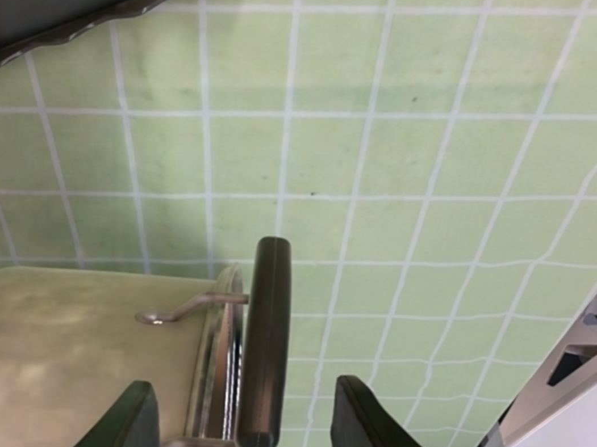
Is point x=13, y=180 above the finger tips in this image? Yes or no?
Yes
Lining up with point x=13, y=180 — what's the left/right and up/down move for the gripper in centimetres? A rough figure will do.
12 cm left, 2 cm up
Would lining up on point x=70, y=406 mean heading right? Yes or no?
No
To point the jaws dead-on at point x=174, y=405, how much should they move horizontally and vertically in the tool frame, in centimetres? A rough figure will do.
3 cm left, 3 cm down
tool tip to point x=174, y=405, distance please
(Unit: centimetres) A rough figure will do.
6 cm
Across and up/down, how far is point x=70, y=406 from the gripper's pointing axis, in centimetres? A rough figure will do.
6 cm left, 3 cm down
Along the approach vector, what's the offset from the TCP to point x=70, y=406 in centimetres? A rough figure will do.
4 cm
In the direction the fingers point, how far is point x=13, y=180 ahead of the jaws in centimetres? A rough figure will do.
17 cm
